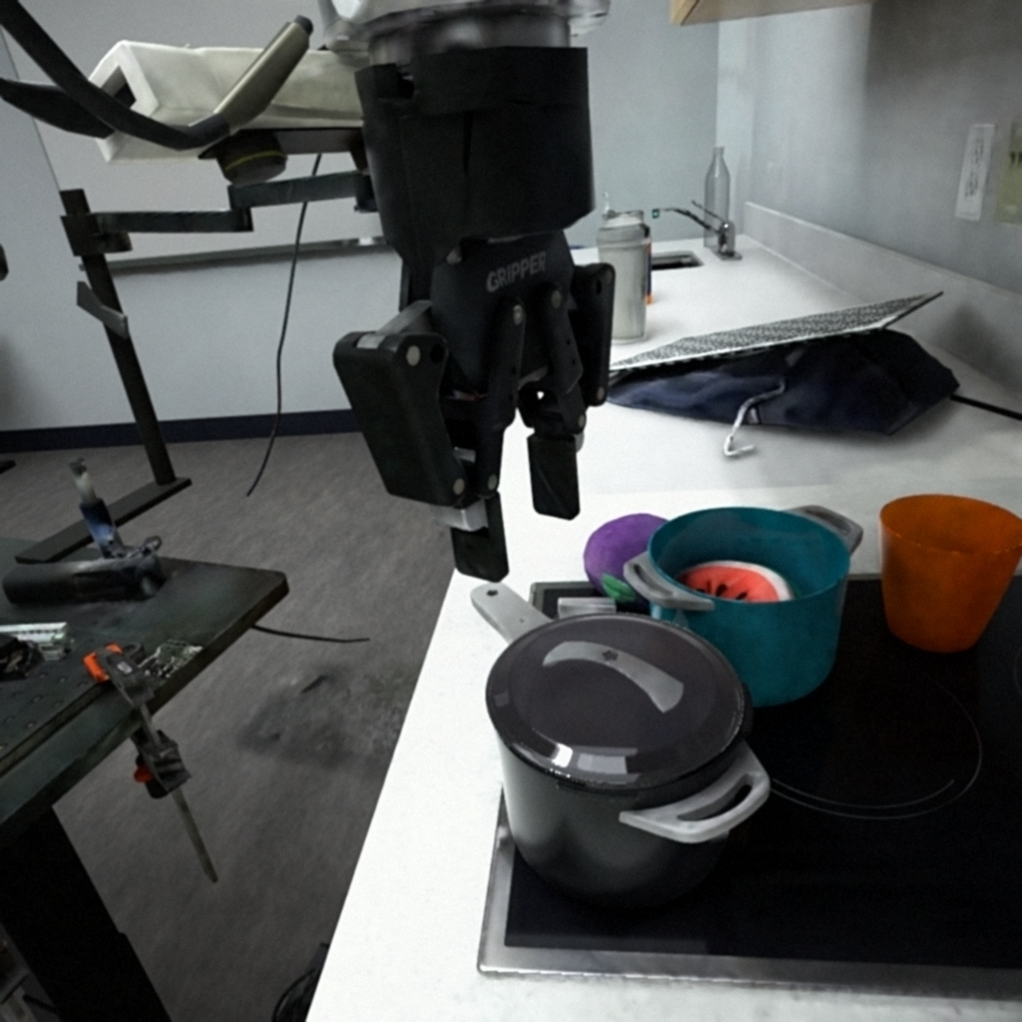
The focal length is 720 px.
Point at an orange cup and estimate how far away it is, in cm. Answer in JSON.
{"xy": [924, 571], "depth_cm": 41.7}
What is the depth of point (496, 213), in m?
0.21
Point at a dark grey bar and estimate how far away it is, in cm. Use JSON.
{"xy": [42, 588], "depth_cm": 77.8}
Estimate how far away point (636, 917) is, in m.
0.31
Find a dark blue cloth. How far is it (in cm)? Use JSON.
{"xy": [838, 383], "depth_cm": 73.7}
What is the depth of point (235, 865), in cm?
140.0
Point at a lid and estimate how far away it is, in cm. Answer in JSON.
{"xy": [599, 722], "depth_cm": 29.3}
